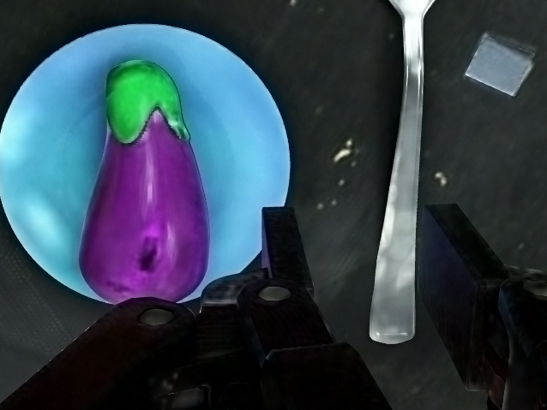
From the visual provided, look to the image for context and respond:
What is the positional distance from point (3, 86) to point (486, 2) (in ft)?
0.530

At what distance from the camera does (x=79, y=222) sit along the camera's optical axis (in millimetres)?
268

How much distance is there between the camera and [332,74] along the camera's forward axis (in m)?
0.267

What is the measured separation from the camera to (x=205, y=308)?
0.432ft

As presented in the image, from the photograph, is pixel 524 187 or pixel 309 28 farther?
pixel 524 187

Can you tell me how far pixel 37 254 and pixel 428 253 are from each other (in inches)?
5.96

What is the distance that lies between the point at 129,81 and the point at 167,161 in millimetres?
26

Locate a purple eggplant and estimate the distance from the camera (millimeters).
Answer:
(135, 205), 232 millimeters

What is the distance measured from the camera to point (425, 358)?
0.312 meters

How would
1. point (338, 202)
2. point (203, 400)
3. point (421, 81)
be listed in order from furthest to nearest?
1. point (338, 202)
2. point (421, 81)
3. point (203, 400)

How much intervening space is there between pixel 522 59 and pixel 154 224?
13.5cm

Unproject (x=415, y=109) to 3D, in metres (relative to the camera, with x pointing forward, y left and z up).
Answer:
(0.264, -0.046, 0.032)

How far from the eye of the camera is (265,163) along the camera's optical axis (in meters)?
0.263

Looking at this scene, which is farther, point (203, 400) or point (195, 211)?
point (195, 211)

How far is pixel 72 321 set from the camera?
0.963 feet

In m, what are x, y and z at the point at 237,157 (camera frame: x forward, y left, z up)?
(0.263, 0.012, 0.016)

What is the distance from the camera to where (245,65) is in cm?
24.9

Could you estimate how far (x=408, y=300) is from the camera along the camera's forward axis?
0.988ft
